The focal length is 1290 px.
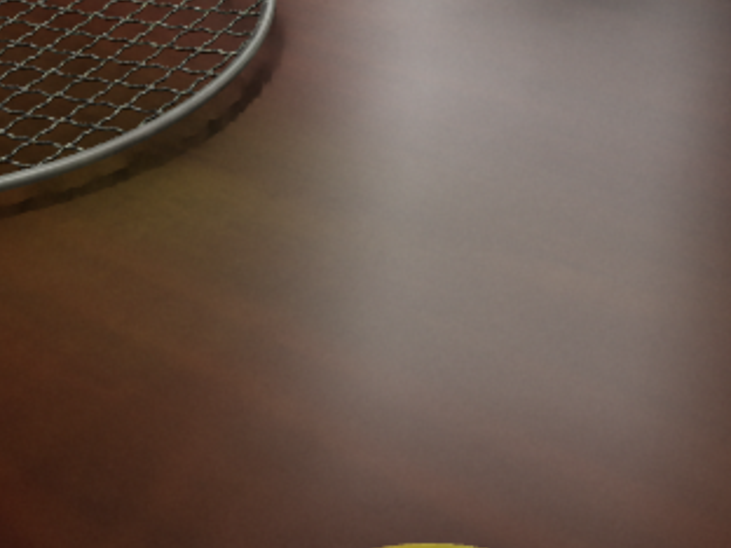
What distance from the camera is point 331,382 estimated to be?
0.306m

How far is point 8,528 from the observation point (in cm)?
26.6

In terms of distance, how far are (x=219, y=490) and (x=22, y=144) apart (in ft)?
0.580

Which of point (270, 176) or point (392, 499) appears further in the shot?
point (270, 176)

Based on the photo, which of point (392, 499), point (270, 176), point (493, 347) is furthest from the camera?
point (270, 176)

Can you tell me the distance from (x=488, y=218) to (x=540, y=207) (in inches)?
0.62

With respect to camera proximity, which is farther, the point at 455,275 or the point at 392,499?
the point at 455,275

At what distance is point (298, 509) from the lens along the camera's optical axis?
271 mm

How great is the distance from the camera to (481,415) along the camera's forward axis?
297 mm

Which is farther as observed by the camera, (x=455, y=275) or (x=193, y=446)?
(x=455, y=275)

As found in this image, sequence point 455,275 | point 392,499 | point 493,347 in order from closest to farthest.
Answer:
point 392,499, point 493,347, point 455,275

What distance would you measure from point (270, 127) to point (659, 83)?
12.7cm

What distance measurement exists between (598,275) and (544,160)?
0.200 ft

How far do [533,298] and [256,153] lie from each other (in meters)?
0.109

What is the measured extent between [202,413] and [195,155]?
124 mm

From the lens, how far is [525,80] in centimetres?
43.7

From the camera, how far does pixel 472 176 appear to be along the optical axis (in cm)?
38.6

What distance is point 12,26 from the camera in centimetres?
48.5

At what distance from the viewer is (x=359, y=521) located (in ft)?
0.881

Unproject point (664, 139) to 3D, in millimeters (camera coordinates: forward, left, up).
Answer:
(402, -89, 40)

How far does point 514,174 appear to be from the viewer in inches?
15.21

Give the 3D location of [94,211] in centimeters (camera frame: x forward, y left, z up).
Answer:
(37.2, 7.9, 1.8)

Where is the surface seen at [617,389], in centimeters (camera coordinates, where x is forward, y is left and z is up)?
(30.4, -5.7, -2.7)
